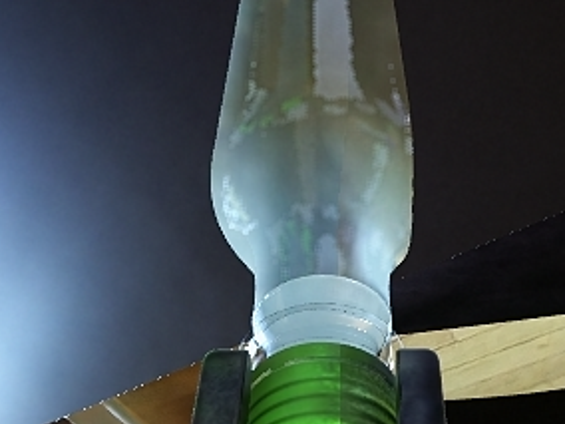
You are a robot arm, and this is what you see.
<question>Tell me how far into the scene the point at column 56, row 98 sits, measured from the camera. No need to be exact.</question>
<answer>42cm</answer>
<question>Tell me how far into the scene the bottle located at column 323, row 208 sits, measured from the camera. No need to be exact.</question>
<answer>16cm</answer>
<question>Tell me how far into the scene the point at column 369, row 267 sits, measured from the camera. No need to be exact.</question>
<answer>15cm</answer>
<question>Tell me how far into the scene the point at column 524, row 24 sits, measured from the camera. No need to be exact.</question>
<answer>39cm</answer>
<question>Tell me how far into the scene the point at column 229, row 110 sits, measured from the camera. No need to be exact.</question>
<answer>18cm</answer>
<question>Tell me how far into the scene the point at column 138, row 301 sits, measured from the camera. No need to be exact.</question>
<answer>51cm</answer>
